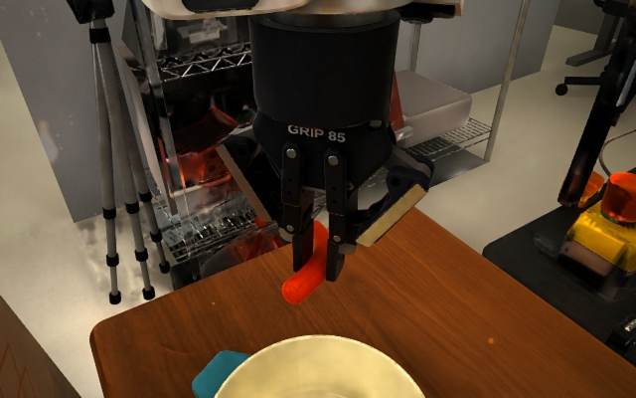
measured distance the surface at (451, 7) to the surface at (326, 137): 10.9 cm
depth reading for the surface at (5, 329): 30.9 cm
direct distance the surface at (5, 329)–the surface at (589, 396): 40.1 cm
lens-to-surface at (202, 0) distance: 16.6 cm
